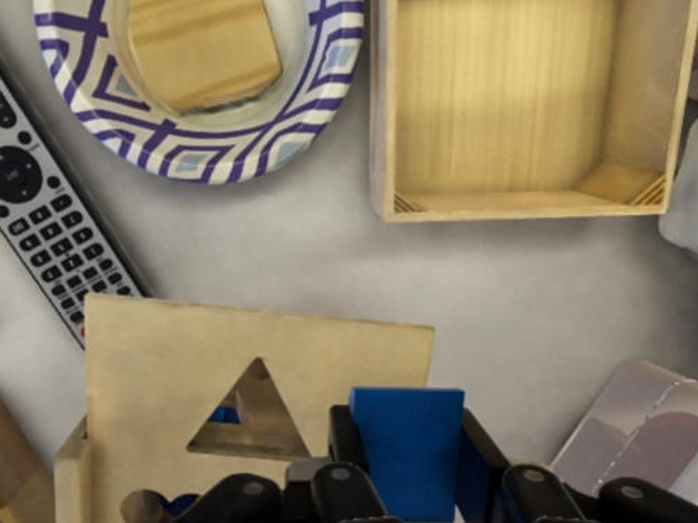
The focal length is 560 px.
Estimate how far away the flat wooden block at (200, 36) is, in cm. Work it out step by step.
Real span ≈ 7.3 cm
Opposite edges: (131, 56), (269, 17)
Span in pixels = √((269 - 131)² + (56 - 17)²) = 143 px
Depth = focal length · real span / span in pixels = 560 · 7.3 / 143 = 28.6 cm
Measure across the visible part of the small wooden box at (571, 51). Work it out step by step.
Real span ≈ 13.7 cm
Opposite edges: (370, 58), (693, 48)
Span in pixels = √((693 - 370)² + (58 - 48)²) = 323 px
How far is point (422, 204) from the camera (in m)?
0.278
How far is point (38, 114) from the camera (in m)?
0.294
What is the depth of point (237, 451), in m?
0.218
